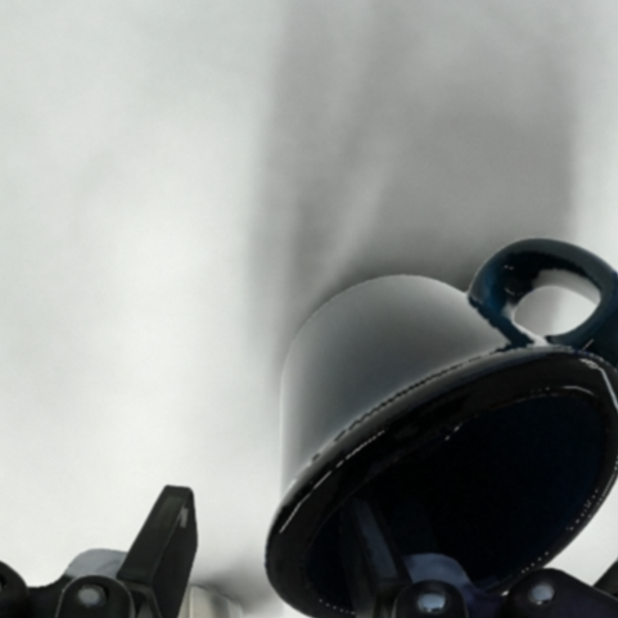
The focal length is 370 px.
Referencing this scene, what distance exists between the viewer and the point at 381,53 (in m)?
0.120

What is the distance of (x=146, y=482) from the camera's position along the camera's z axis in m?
0.175

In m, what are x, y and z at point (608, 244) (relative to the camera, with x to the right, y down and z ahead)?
(0.163, -0.027, 0.155)

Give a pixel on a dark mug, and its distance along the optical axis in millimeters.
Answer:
(471,387), 61 millimeters

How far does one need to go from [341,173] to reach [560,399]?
11.0cm

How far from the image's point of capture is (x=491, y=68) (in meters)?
0.124

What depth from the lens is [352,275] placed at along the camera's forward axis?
14.7 centimetres

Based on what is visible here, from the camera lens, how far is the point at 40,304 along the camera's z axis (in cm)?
14.1

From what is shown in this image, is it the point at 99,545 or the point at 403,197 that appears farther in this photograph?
the point at 99,545

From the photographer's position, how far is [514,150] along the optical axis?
136 millimetres

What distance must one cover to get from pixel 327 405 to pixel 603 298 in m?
0.078

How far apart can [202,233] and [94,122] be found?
0.066 m

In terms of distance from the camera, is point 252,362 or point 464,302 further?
point 252,362

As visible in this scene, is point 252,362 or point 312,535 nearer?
point 312,535

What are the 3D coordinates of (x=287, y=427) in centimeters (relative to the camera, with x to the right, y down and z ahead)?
(-0.6, 3.4, 10.5)

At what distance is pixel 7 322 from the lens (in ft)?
0.466

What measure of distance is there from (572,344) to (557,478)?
2.08 inches

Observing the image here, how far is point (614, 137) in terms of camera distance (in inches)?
5.41
